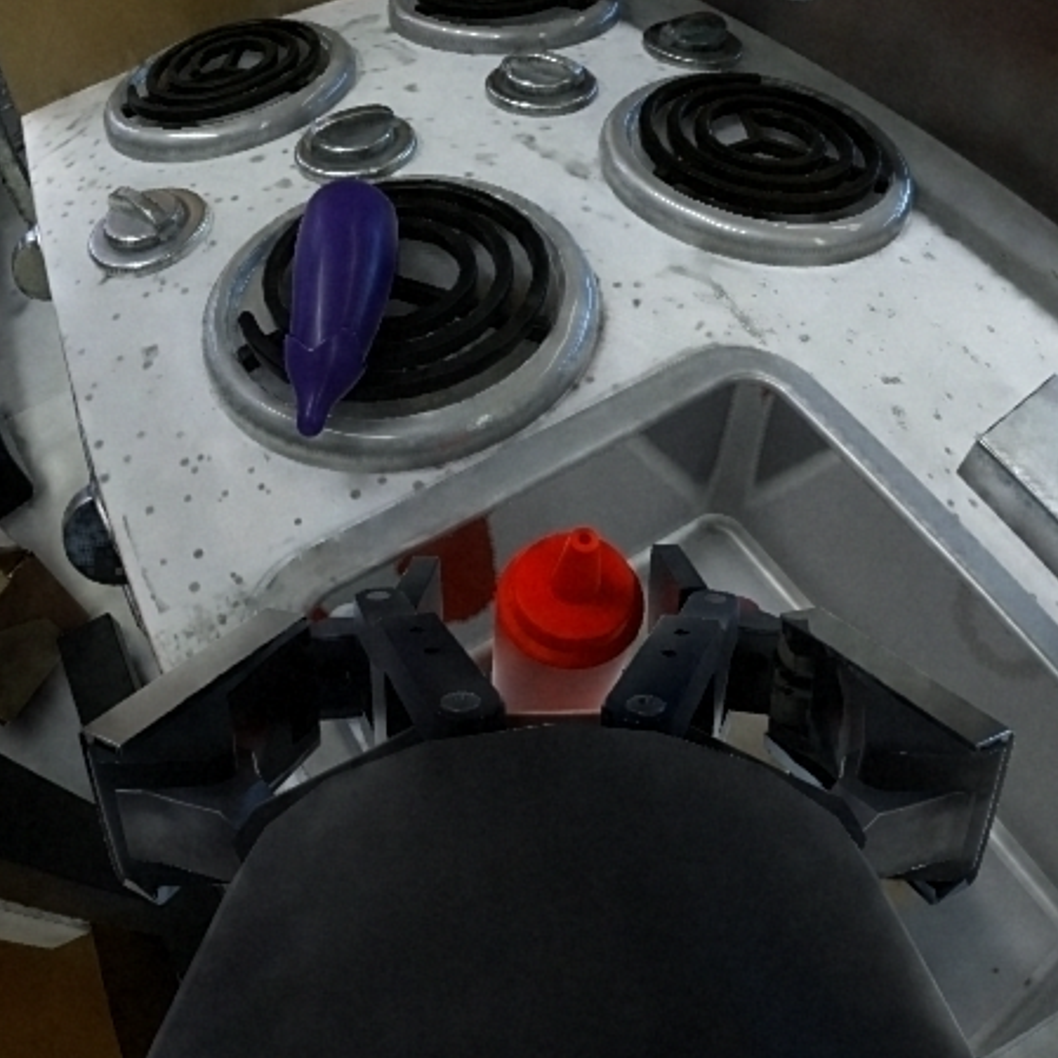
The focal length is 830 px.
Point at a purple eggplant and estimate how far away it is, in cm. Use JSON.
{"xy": [366, 232], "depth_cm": 22.9}
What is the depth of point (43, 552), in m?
0.843
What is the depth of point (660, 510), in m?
0.276
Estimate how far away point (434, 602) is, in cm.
18.6
